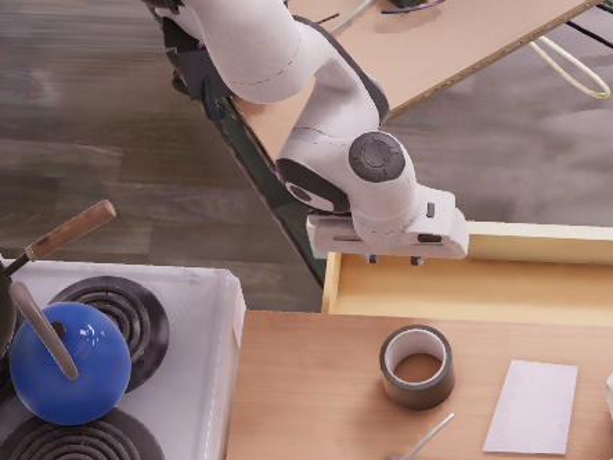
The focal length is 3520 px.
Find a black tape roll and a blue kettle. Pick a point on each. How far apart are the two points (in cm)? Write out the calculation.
Black tape roll: at (436, 342), depth ~ 448.4 cm
Blue kettle: at (61, 405), depth ~ 442.4 cm
Offset across the image ~ 47.8 cm
Depth offset = 448.4 - 442.4 = 6.0 cm
Distance = sqrt(offset across the image**2 + depth offset**2) = sqrt(47.8**2 + 6.0**2) = 48.2 cm
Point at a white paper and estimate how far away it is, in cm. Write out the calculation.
Pixel: (538, 417)
Opposite edges: (496, 404), (571, 414)
Size in pixels = sqrt((571 - 496)**2 + (414 - 404)**2) = 76 px
True size ~ 9.6 cm
Depth = focal length * true size / size in pixels = 3520 * 9.6 / 76 = 444.6 cm
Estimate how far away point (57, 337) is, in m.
4.33
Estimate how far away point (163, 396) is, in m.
4.51
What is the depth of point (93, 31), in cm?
583.6
